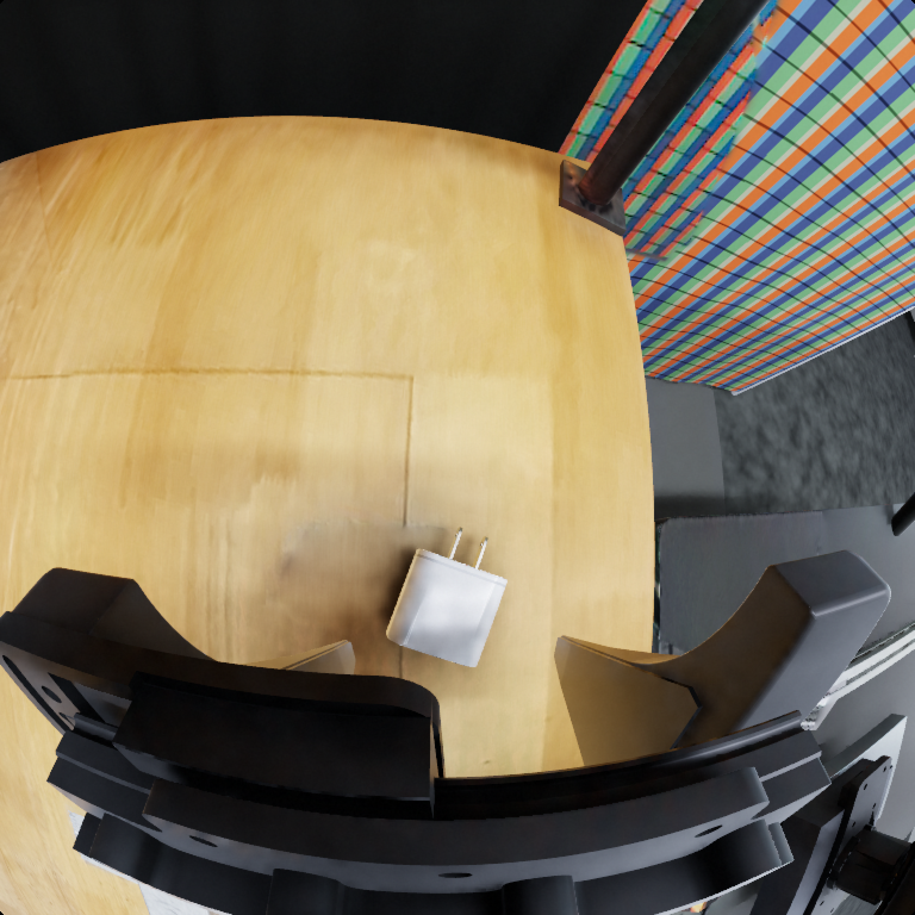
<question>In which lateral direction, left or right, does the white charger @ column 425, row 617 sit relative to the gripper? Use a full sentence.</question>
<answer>From the hand's current position, the white charger @ column 425, row 617 is to the left.</answer>
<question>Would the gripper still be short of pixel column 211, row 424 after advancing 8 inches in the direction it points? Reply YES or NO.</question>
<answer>NO.</answer>
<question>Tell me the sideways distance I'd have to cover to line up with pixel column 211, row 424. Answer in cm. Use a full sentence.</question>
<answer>To line the gripper up with pixel column 211, row 424, it needs to move 12.2 centimetres left.</answer>
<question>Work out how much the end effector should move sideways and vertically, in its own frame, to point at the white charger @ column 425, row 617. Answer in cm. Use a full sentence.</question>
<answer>Aligning the claw with the white charger @ column 425, row 617 in the tool frame takes 1.2 centimetres left and 1.3 centimetres down.</answer>
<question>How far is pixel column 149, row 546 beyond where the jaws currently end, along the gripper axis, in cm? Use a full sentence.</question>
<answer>Depth-wise, along the approach, pixel column 149, row 546 lies in front of the fingers by 4.5 centimetres.</answer>
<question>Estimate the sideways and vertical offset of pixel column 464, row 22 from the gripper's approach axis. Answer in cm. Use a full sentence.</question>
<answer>To line the gripper up with pixel column 464, row 22 in its own frame, it should move 1.1 centimetres right and 31.7 centimetres up.</answer>
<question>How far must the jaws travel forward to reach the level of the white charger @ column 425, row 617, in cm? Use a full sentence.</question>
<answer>Along the gripper's pointing direction, the white charger @ column 425, row 617 lies ahead of the fingertips by 2.9 centimetres.</answer>
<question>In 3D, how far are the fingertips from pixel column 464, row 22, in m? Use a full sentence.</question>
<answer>Pixel column 464, row 22 lies roughly 0.390 metres from the fingertips.</answer>
